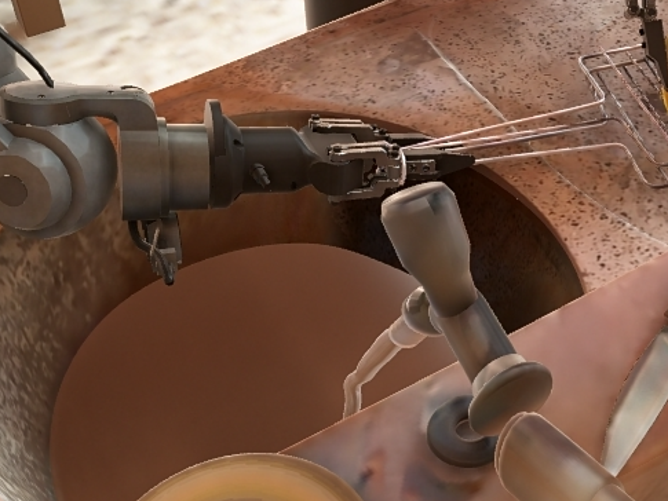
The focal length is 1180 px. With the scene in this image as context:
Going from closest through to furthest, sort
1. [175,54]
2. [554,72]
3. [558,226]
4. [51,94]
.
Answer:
[51,94], [558,226], [554,72], [175,54]

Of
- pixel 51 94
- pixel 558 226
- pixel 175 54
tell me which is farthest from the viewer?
pixel 175 54

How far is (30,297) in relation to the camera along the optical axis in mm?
912

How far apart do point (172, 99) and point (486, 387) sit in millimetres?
667

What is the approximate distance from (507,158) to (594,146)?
0.235 feet

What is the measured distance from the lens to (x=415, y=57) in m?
1.015

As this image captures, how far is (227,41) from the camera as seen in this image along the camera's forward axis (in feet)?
8.708

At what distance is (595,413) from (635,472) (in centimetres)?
2.7

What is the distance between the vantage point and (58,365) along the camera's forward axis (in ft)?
3.062

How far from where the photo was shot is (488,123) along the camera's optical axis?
0.952 metres

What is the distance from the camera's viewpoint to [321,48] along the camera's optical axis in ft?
3.387

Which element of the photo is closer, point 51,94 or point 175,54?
point 51,94

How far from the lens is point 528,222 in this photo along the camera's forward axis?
886mm

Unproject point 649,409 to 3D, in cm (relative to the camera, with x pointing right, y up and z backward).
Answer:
(11.2, -5.6, -41.1)

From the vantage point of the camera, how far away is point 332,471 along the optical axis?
0.409 meters

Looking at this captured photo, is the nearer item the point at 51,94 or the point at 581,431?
the point at 581,431

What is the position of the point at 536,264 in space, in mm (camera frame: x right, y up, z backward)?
(153, -11, -886)

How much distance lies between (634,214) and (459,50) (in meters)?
0.222

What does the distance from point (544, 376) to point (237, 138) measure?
504 millimetres

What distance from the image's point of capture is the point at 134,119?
2.696ft

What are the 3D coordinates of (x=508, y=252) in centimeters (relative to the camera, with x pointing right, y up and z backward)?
(13.6, -0.2, -91.1)

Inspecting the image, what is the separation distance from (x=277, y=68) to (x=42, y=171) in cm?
28.8

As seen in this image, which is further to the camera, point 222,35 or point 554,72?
point 222,35
